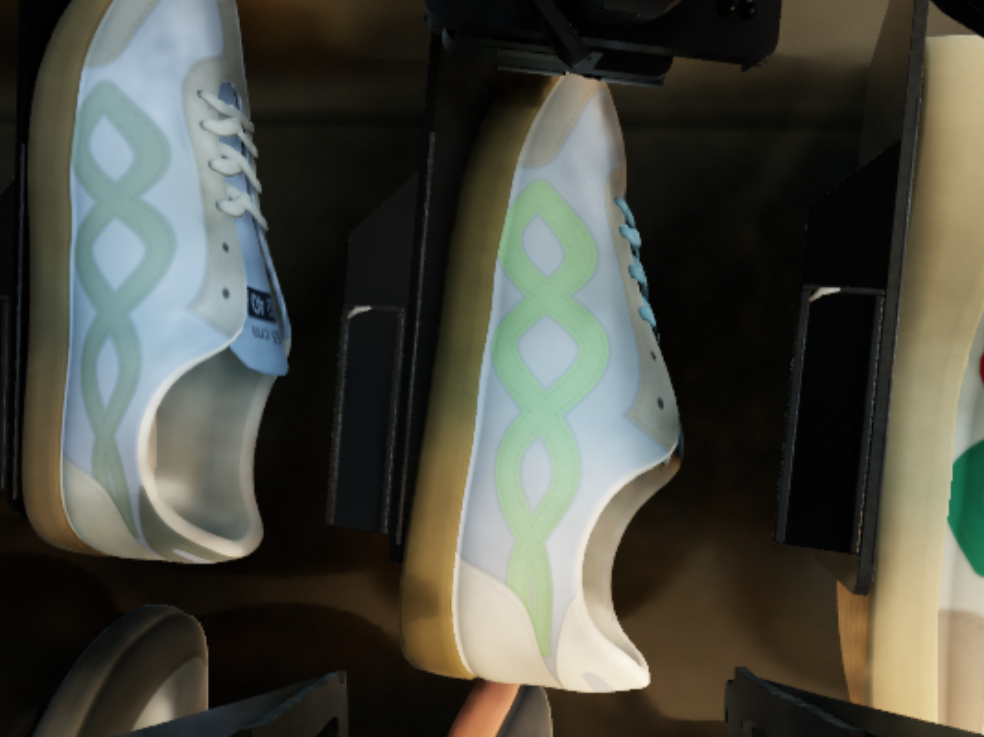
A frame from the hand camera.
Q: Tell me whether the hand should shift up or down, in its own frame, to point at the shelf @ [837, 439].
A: up
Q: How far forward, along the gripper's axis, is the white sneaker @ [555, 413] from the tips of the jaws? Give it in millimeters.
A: 86
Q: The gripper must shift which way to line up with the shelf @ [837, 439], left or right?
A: right
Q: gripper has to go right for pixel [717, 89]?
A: Yes.
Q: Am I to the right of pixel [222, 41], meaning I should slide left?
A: Yes.
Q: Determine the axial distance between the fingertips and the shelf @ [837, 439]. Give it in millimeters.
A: 49
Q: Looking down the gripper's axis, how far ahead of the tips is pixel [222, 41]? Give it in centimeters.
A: 17.8
